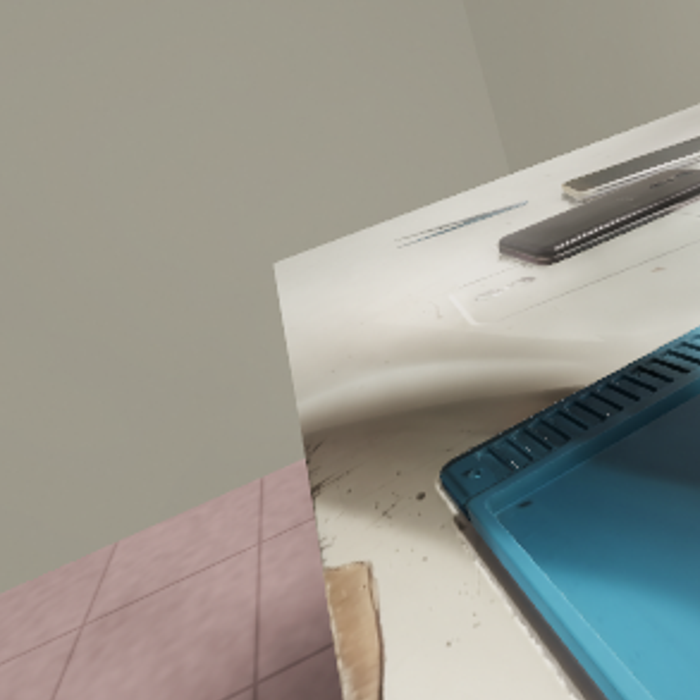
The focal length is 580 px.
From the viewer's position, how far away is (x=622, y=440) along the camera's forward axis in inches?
5.67

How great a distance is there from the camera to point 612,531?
119 millimetres

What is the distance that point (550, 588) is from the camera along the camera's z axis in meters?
0.108

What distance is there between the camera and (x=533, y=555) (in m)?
0.124

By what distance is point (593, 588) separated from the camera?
4.27 inches

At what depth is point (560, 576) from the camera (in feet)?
0.377
